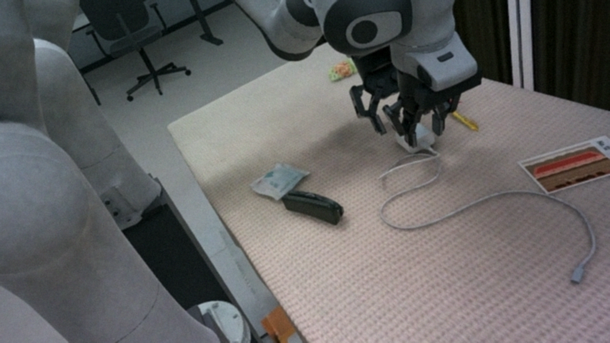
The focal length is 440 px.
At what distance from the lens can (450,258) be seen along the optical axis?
23.27 inches

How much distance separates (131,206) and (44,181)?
0.630m

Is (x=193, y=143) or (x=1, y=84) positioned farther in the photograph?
(x=193, y=143)

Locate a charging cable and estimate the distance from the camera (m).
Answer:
(577,272), 0.510 m

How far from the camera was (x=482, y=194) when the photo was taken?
26.22 inches

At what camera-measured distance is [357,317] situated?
1.849ft

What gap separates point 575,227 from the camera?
0.567m

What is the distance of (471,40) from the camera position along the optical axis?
1.235 m

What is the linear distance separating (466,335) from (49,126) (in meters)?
0.768

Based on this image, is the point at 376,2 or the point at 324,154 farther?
the point at 324,154

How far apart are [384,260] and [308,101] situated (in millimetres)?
596

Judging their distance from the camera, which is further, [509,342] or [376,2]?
[376,2]

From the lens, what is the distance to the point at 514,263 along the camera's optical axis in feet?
1.817

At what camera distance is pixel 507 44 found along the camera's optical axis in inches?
44.45

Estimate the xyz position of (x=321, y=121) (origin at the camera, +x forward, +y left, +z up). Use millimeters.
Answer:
(1016, -38, 115)

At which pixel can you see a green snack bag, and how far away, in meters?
(345, 65), 1.181 meters

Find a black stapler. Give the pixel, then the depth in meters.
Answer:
(314, 201), 0.722 meters

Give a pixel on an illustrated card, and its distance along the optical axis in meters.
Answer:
(547,167), 0.664 meters

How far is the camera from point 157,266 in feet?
3.292

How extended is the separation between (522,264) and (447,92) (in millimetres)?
242

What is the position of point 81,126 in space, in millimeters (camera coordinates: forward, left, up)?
(828, 421, 84)
